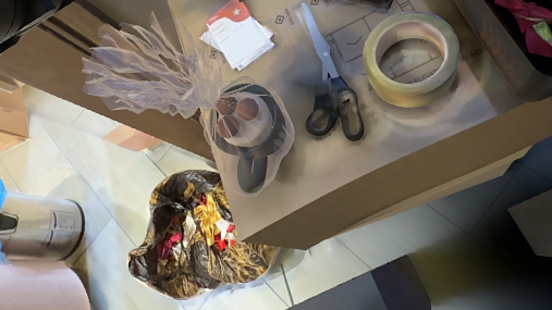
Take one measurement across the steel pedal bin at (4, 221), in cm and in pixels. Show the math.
True span ≈ 24.4 cm
Opposite edges: (13, 191), (13, 259)
Apparent span = 259 − 191 = 68 px
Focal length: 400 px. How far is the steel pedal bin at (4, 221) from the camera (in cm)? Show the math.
Depth = focal length × true span ÷ apparent span = 400 × 24.4 ÷ 68 = 143.5 cm
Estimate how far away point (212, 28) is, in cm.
59.3
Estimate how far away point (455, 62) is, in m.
0.431
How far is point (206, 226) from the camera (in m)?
1.295
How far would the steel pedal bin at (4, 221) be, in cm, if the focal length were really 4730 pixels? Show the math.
Depth = focal length × true span ÷ apparent span = 4730 × 24.4 ÷ 68 = 1697.2 cm
